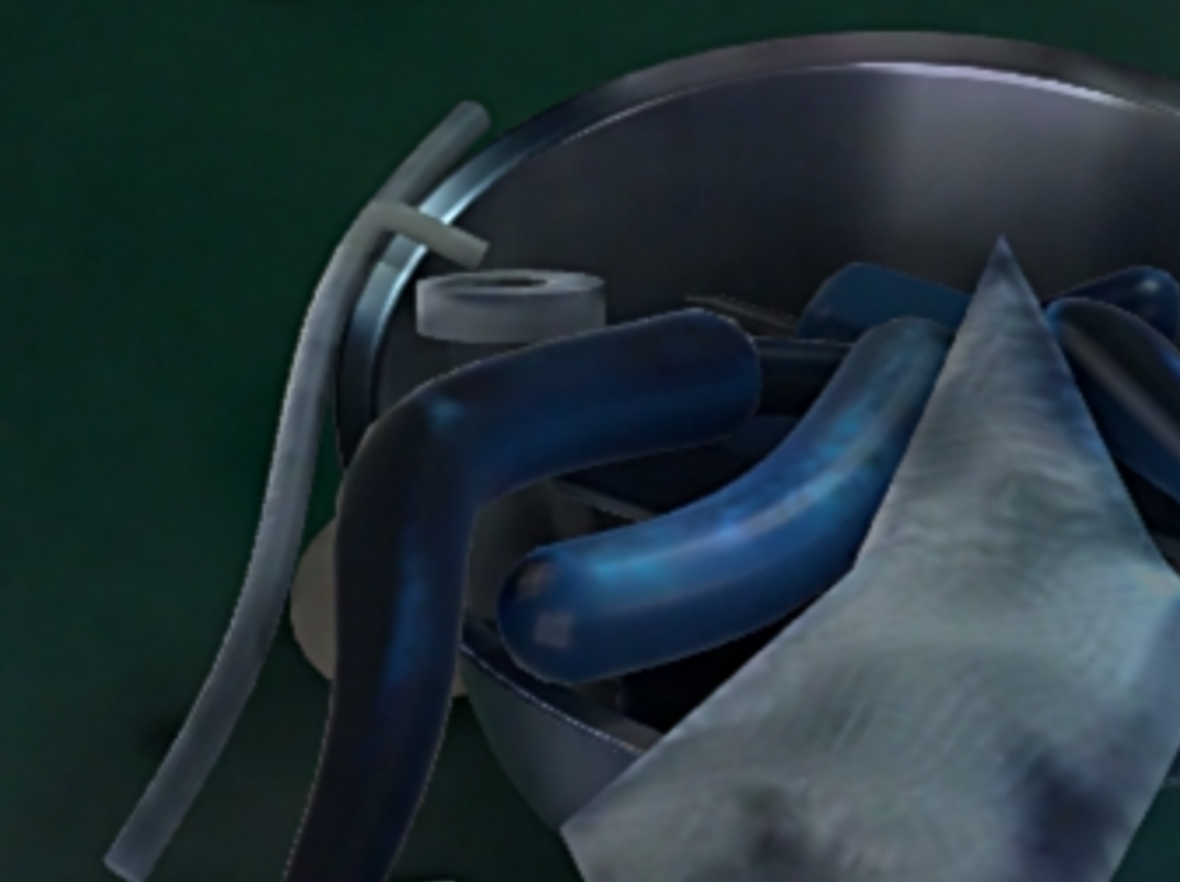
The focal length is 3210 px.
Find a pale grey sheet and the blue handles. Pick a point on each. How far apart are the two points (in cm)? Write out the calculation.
Pale grey sheet: at (954, 645), depth: about 34.8 cm
Blue handles: at (586, 621), depth: about 34.8 cm
Offset in the image plane: about 4.0 cm
Depth offset = 34.8 - 34.8 = 0.0 cm
Distance = sqrt(offset in the image plane^2 + depth offset^2) = sqrt(4.0^2 + 0.0^2) = 4.0 cm
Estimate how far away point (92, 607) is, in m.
0.46
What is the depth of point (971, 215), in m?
0.45
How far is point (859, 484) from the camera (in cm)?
36.7
